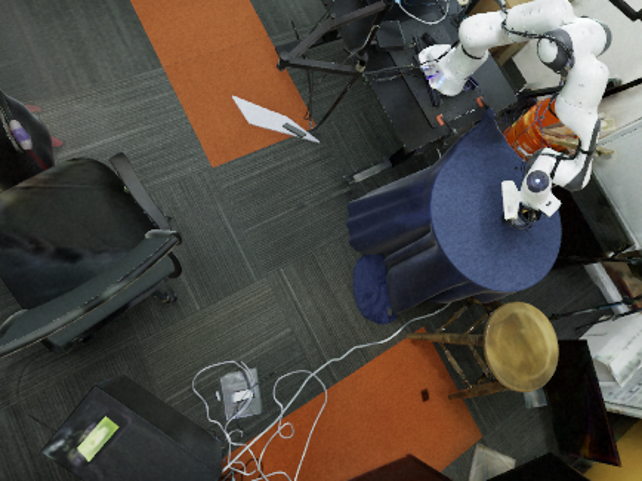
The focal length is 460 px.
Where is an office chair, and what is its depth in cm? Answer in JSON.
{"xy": [76, 222], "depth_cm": 161.7}
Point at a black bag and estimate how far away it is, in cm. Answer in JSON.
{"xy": [22, 132], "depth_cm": 163.0}
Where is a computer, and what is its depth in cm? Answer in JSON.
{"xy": [144, 441], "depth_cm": 147.7}
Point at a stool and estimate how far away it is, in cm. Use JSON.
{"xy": [511, 354], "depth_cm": 185.5}
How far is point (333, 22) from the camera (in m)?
1.369
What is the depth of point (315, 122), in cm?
256.8
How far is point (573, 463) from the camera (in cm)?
240.7
